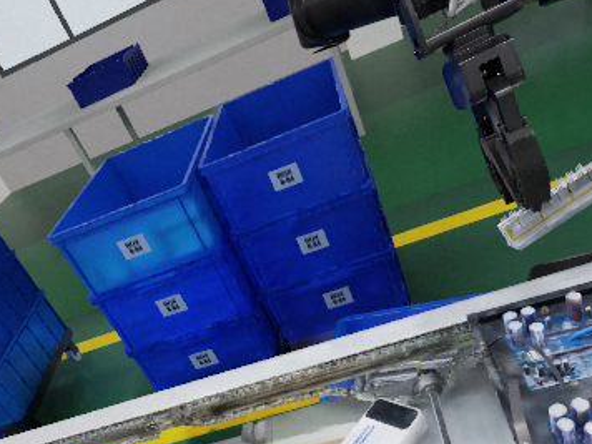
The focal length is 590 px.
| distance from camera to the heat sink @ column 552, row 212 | 63.8 cm |
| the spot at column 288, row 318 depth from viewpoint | 176.4 cm |
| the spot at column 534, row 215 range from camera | 63.5 cm |
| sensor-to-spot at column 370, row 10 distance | 75.4 cm |
